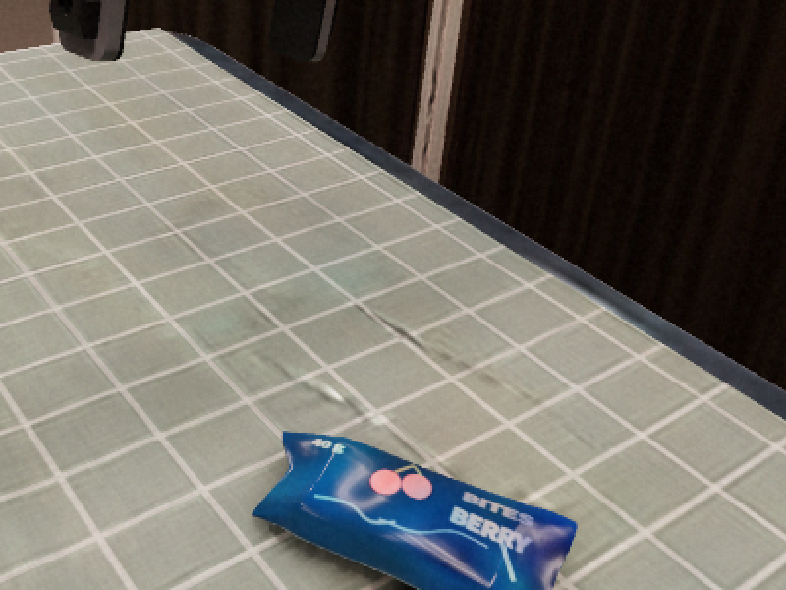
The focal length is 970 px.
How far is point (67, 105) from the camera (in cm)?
75.0
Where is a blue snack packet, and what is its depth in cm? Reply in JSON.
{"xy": [517, 547], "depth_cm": 36.2}
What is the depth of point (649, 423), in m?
0.46
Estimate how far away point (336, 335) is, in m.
0.51
